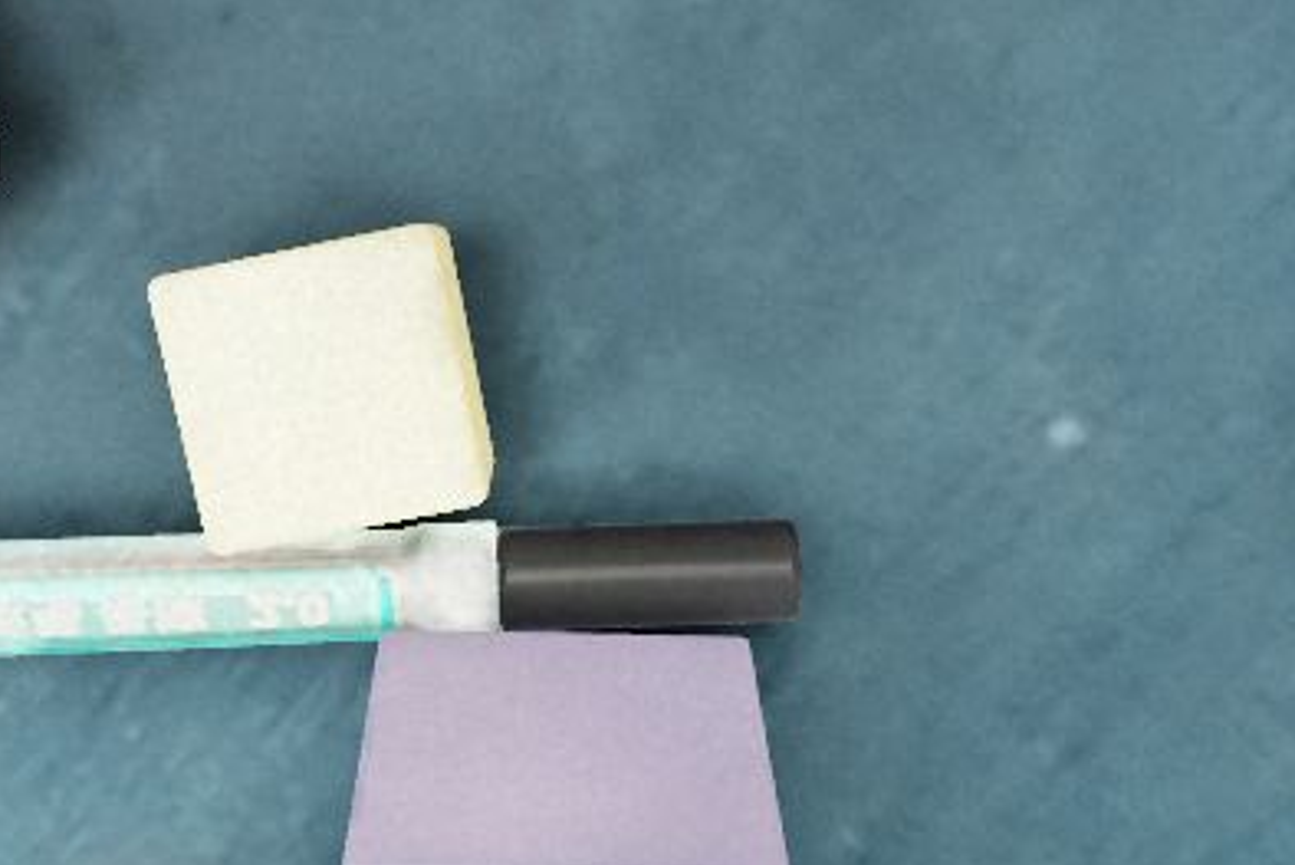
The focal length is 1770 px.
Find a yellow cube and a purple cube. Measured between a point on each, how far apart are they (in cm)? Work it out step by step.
Yellow cube: pixel (271, 435), depth ≈ 21.5 cm
Purple cube: pixel (573, 777), depth ≈ 20.9 cm
Offset across the image ≈ 5.5 cm
Depth offset = 21.5 − 20.9 = 0.6 cm
Total distance = √(offset across the image² + depth offset²) = √(5.5² + 0.6²) = 5.5 cm
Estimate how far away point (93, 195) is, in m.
0.244
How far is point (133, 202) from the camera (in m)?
0.245
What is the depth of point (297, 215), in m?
0.245
